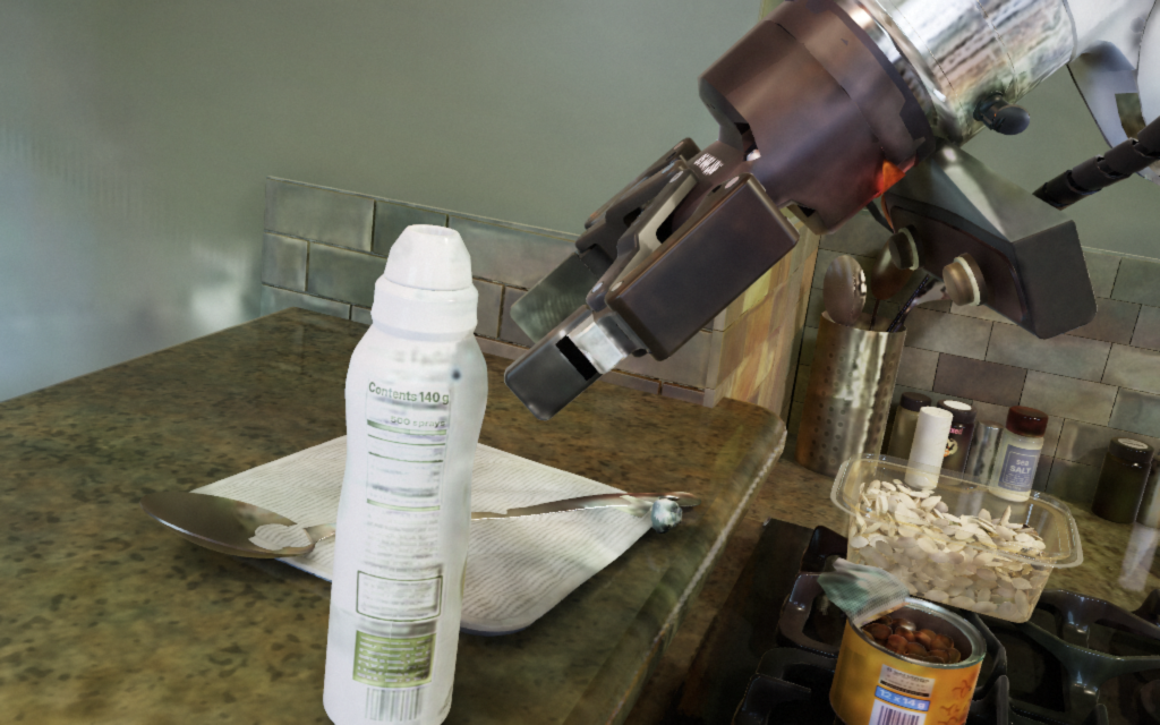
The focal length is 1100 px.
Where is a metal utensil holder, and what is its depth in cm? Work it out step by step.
Location: (841, 410)
Opposite edges: (832, 477), (865, 312)
Span in pixels = sqrt((865 - 832)^2 + (477 - 312)^2) = 168 px
Physical span ≈ 20.3 cm
Distance = focal length * physical span / span in pixels = 1100 * 20.3 / 168 = 132.9 cm
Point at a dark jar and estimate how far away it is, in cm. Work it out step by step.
Location: (1115, 505)
Opposite edges: (1111, 520), (1127, 461)
Span in pixels = sqrt((1127 - 1111)^2 + (520 - 461)^2) = 61 px
Physical span ≈ 7.2 cm
Distance = focal length * physical span / span in pixels = 1100 * 7.2 / 61 = 129.8 cm
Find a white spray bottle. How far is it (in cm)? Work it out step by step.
Location: (403, 394)
Opposite edges: (339, 498), (471, 507)
Span in pixels = sqrt((471 - 339)^2 + (507 - 498)^2) = 132 px
Physical span ≈ 5.0 cm
Distance = focal length * physical span / span in pixels = 1100 * 5.0 / 132 = 41.7 cm
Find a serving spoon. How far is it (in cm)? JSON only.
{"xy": [189, 518], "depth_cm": 55.8}
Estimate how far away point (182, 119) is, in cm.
102.0
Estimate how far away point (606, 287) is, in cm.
35.2
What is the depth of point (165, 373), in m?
0.80
